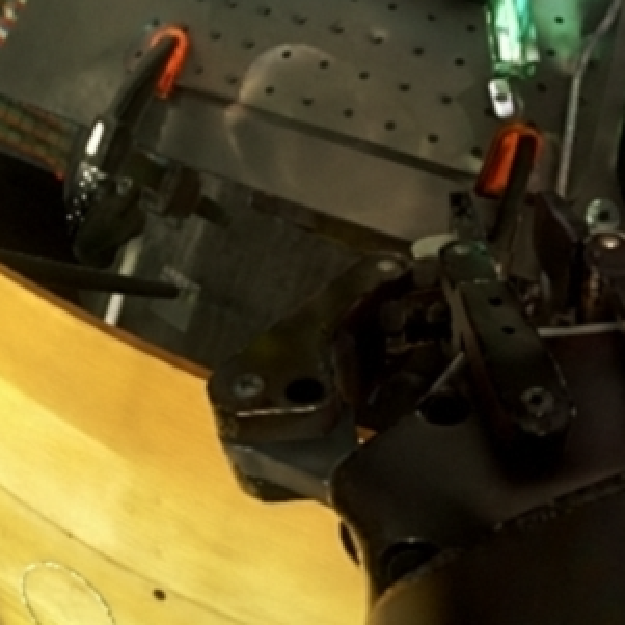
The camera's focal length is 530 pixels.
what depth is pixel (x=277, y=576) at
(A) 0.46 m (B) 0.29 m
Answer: (B)
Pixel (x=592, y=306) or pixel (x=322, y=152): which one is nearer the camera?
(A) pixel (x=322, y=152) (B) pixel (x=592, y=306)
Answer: (B)
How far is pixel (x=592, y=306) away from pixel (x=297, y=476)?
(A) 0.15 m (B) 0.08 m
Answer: (B)
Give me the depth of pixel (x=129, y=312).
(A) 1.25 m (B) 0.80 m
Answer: (A)
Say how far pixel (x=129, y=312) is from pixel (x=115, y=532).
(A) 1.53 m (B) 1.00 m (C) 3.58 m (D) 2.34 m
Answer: (B)
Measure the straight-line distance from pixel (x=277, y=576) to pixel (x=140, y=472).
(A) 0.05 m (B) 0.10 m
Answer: (B)
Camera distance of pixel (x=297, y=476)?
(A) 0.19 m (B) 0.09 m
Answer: (B)
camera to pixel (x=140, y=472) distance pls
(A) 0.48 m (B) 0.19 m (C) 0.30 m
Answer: (C)
